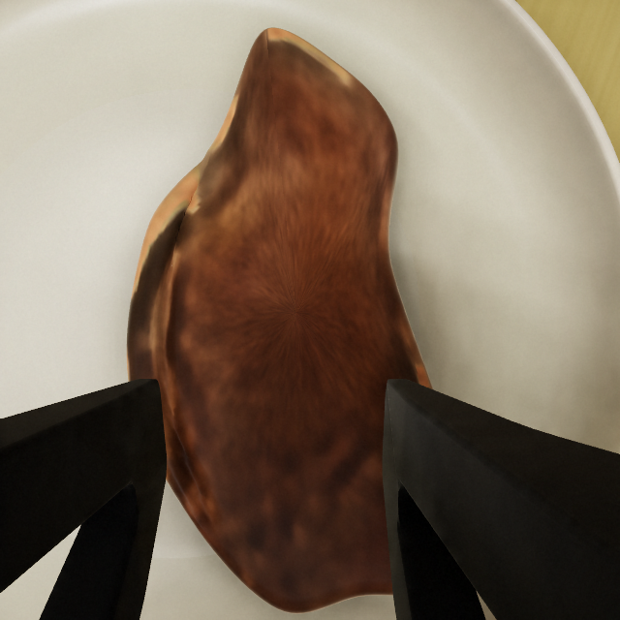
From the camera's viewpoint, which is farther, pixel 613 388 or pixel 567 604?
pixel 613 388

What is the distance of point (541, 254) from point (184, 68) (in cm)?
11.0

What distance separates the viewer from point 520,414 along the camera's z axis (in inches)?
6.39

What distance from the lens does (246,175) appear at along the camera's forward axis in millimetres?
157

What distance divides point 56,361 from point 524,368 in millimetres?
118

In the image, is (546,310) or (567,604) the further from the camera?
(546,310)

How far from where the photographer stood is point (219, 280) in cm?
15.2

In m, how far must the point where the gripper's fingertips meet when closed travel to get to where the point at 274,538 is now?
0.064

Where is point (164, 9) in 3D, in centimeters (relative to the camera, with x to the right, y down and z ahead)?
(-4.1, -8.5, 18.8)

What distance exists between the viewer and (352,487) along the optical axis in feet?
0.469

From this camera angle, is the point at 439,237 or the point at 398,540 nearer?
the point at 398,540

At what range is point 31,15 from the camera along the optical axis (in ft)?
0.602

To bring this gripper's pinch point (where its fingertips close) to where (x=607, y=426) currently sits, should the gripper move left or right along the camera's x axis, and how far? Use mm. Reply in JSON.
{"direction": "right", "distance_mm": 68}

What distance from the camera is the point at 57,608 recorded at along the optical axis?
66 millimetres

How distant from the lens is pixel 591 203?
156mm

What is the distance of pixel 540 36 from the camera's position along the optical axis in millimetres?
154

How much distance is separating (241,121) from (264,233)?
0.030 metres

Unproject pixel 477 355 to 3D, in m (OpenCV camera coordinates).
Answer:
(0.043, 0.012, 0.169)

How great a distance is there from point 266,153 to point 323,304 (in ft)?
0.129

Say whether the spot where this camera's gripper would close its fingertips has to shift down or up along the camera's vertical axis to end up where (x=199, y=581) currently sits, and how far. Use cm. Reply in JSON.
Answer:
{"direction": "down", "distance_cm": 5.0}

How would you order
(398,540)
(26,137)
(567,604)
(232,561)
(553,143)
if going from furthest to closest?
(26,137)
(553,143)
(232,561)
(398,540)
(567,604)

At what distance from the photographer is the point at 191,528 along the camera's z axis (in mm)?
162

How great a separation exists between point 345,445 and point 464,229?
6.9 centimetres

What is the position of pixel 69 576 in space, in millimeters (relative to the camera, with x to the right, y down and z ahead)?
(-25, 28, 69)

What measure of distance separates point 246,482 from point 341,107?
0.092 meters

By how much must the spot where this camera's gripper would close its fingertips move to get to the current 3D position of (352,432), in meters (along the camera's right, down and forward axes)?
(0.014, 0.012, 0.058)

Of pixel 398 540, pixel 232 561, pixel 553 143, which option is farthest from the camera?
pixel 553 143
